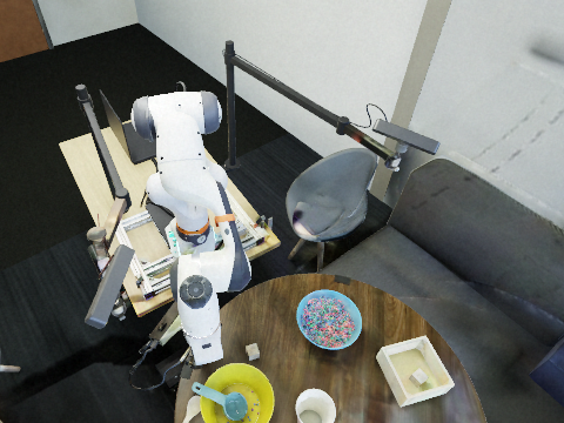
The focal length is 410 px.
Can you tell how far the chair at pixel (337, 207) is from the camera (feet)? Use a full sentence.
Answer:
The camera is separated from the chair at pixel (337, 207) by 7.6 ft.
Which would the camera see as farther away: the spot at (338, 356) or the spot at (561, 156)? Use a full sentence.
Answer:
As for the spot at (338, 356) and the spot at (561, 156), the farther away is the spot at (561, 156).
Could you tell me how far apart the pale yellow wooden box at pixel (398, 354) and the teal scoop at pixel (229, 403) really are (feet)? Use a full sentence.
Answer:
Measured in 3D, the distance from the pale yellow wooden box at pixel (398, 354) to the teal scoop at pixel (229, 403) is 1.5 ft.
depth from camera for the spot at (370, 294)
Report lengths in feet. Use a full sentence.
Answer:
The range from the camera to the spot at (370, 294) is 4.2 ft.
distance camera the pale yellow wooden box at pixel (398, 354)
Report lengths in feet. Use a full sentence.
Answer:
The distance from the camera to the pale yellow wooden box at pixel (398, 354) is 3.7 ft.
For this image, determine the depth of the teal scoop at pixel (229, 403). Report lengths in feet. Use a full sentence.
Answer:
The distance between the lens and the teal scoop at pixel (229, 403) is 3.3 ft.
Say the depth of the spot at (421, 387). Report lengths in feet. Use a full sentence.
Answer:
The distance from the camera to the spot at (421, 387) is 3.6 ft.
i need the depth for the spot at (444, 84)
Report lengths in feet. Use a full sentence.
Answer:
The spot at (444, 84) lies at roughly 7.4 ft from the camera.
